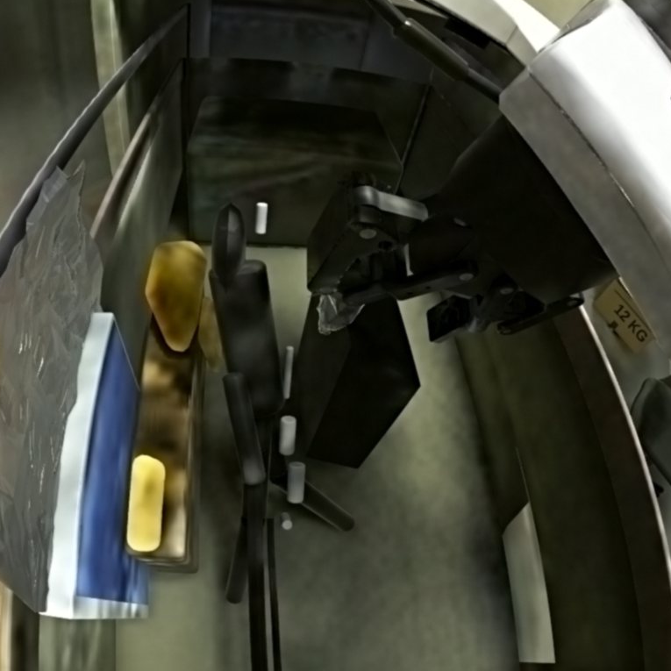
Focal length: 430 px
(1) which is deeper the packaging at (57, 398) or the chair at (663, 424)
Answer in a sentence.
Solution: Of the packaging at (57, 398) and the chair at (663, 424), the one with the larger depth is the chair.
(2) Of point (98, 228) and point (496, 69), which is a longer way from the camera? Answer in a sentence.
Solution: Of point (98, 228) and point (496, 69), the camera is farther from point (496, 69).
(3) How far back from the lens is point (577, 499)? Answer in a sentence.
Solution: Seen from the camera, point (577, 499) lies at a depth of 10.1in.
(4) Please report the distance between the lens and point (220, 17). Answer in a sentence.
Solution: Seen from the camera, point (220, 17) lies at a depth of 29.4in.
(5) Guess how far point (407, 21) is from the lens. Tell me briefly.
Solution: The distance from the camera to point (407, 21) is 3.5in.
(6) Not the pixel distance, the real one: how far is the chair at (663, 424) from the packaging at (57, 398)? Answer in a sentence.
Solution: In the real scene, the chair at (663, 424) and the packaging at (57, 398) are separated by 69.0in, point to point.
